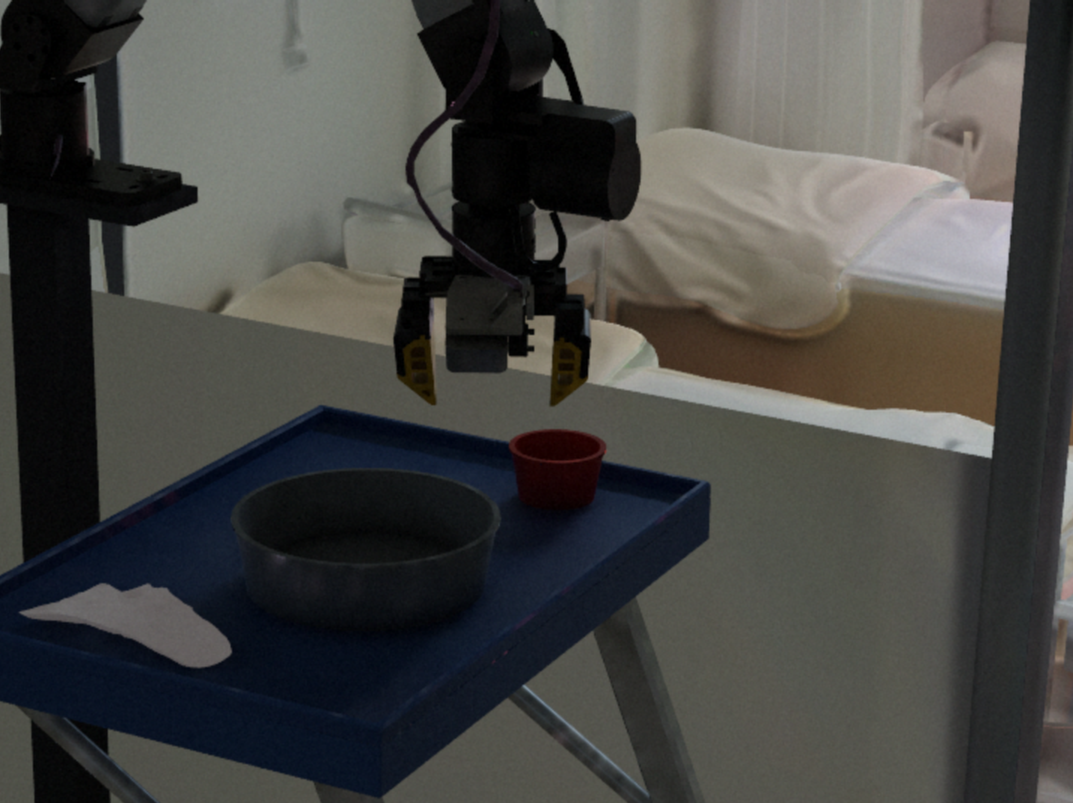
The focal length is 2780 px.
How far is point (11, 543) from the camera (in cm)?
270.8
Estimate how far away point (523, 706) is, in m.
2.082
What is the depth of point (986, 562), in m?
2.239
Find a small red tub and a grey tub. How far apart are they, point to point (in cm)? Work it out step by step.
Small red tub: pixel (555, 455), depth ≈ 207.9 cm
Grey tub: pixel (365, 533), depth ≈ 196.1 cm
Gap across the image ≈ 13.8 cm
Depth gap = 207.9 − 196.1 = 11.8 cm
Straight-line distance = √(gap across the image² + depth gap²) = √(13.8² + 11.8²) = 18.2 cm
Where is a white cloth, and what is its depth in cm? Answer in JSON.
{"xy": [189, 630], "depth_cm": 178.2}
